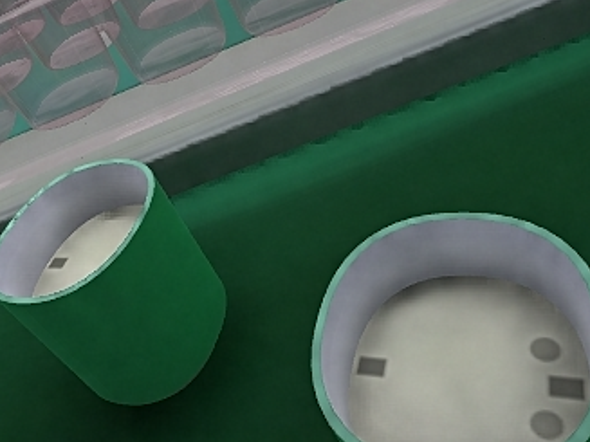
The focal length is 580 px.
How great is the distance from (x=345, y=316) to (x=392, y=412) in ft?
0.038

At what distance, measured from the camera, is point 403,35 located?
144 mm

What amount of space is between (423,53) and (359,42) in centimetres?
1.8

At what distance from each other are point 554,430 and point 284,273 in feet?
0.219

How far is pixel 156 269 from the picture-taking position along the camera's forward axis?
91mm

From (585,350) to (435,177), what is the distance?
0.065m

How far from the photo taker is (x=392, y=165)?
13.3 centimetres

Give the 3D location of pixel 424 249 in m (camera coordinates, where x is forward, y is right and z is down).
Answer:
(0.074, 0.016, 0.003)

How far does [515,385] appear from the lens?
0.214 ft

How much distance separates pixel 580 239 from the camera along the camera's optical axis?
105 millimetres

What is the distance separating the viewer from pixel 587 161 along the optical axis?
0.117 meters

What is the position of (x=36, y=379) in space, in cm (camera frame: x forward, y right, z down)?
(12.2, -5.4, 3.3)

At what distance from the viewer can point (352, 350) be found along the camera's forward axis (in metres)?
0.073

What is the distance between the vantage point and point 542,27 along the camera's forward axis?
0.140 m

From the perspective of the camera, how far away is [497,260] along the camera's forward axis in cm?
7.2

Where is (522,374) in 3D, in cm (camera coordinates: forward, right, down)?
(6.6, 2.4, 1.6)
